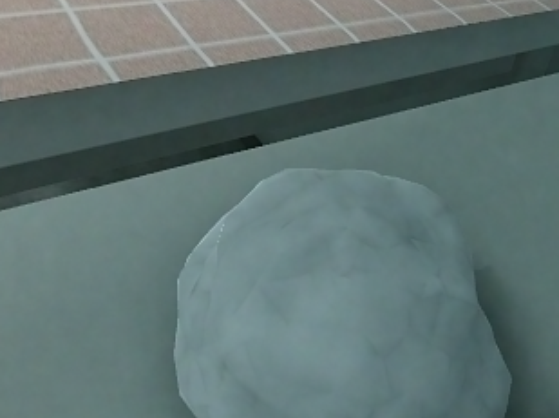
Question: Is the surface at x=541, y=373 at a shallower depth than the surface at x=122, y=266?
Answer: Yes.

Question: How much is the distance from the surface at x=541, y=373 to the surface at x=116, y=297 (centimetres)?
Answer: 12.9

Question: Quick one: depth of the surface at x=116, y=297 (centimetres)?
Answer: 13.5

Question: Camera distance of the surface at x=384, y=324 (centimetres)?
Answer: 6.9

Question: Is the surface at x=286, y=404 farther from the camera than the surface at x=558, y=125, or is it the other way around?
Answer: surface at x=558, y=125

